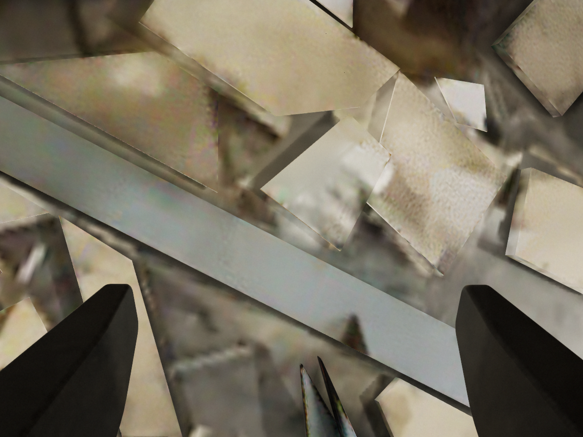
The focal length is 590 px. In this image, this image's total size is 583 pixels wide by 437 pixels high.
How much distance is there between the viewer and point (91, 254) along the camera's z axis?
161 millimetres

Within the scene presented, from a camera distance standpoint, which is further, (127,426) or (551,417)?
(127,426)

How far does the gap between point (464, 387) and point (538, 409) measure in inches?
5.34

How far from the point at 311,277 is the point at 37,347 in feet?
0.362

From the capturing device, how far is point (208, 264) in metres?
0.172

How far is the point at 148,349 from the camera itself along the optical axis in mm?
165

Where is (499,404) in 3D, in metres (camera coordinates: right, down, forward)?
(0.030, 0.027, 0.085)

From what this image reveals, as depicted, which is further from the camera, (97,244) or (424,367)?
(424,367)

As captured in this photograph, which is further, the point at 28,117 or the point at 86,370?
the point at 28,117

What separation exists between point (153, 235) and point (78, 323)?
0.081 meters

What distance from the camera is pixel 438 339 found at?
0.200 metres

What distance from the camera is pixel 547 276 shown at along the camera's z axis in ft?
0.727

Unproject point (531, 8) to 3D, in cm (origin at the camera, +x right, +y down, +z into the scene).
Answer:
(8.9, -7.8, 21.8)

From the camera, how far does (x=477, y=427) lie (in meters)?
0.093

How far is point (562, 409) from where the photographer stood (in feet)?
0.229

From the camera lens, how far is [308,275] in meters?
0.184

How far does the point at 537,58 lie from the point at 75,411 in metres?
0.204
